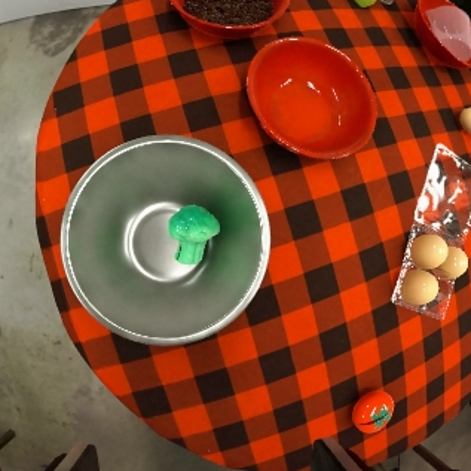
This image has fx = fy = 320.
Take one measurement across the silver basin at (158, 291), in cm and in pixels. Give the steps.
Real size ≈ 19.7 cm
Edges: (165, 135), (165, 345)
Size in the image = 345 - 135 = 210 px
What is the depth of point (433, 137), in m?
0.38
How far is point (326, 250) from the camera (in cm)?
36.2
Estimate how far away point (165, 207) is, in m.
0.36
